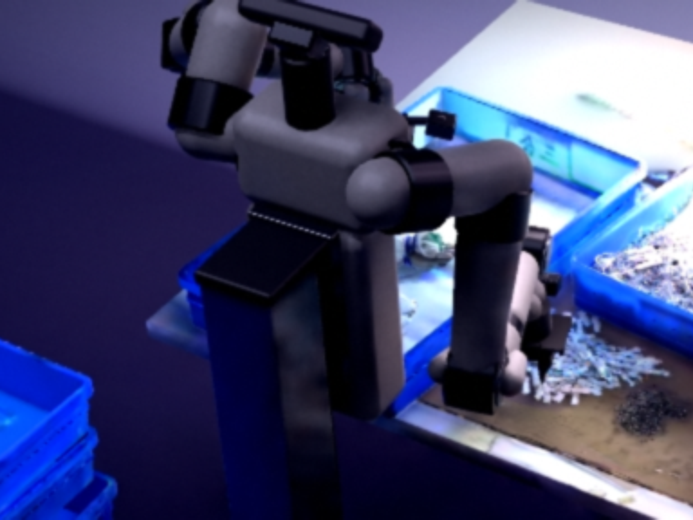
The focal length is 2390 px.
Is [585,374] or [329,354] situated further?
[585,374]

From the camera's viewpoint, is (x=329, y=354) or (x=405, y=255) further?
(x=405, y=255)

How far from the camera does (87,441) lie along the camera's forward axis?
3.351 metres

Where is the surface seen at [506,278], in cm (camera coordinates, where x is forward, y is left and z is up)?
(282.4, -18.8, -2.2)

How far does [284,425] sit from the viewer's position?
9.285 feet

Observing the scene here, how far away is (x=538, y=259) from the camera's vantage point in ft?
10.201

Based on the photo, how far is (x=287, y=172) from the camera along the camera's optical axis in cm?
279.8

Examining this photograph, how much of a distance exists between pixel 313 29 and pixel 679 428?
34.81 inches

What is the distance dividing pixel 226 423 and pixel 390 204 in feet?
1.274

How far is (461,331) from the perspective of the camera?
2.857 metres

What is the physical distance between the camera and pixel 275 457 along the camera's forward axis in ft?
9.414

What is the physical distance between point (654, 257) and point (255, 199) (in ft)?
2.696

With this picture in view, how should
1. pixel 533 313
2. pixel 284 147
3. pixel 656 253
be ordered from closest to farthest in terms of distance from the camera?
pixel 284 147 < pixel 533 313 < pixel 656 253

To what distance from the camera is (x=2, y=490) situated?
127.58 inches

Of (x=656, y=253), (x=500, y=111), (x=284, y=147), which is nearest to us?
(x=284, y=147)

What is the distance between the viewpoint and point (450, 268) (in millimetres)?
3554

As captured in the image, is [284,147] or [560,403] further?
[560,403]

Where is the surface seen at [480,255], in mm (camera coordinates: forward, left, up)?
(2805, -158, 5)

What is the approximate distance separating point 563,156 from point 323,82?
102.9cm

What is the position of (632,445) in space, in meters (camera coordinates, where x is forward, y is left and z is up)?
(3.221, -0.385, -0.249)

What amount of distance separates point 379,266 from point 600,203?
74.8 centimetres

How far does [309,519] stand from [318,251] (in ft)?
1.218

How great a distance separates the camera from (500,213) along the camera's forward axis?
109.68 inches
